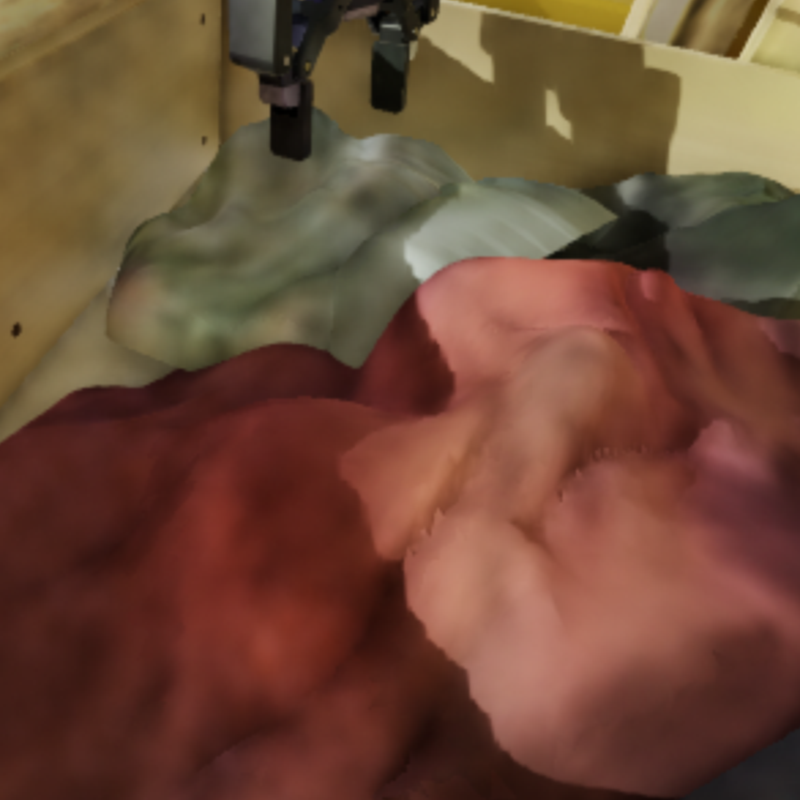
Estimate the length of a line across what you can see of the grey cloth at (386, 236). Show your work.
Physical size: about 28.3 cm
Endpoints: (128, 241), (605, 233)
Size in the image = sqrt((605 - 128)^2 + (241 - 233)^2) = 477 px
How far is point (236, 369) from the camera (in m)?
0.29
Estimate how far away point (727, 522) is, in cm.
17.7
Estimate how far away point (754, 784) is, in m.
0.16
